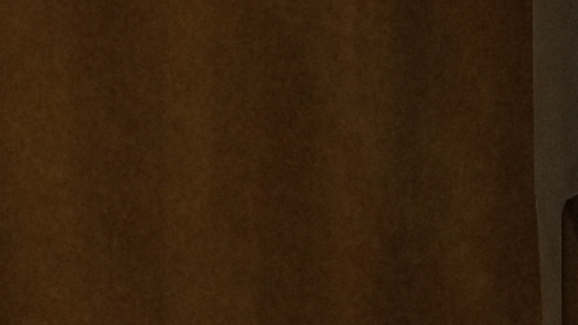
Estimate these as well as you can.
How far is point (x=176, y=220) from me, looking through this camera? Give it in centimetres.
about 35.8 centimetres
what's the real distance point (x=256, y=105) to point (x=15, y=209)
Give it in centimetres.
about 5.8 centimetres
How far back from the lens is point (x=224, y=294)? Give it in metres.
about 0.365 metres
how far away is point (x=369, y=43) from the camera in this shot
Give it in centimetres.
about 33.8 centimetres
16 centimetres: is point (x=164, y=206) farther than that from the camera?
yes
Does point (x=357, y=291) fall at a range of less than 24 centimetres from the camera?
no
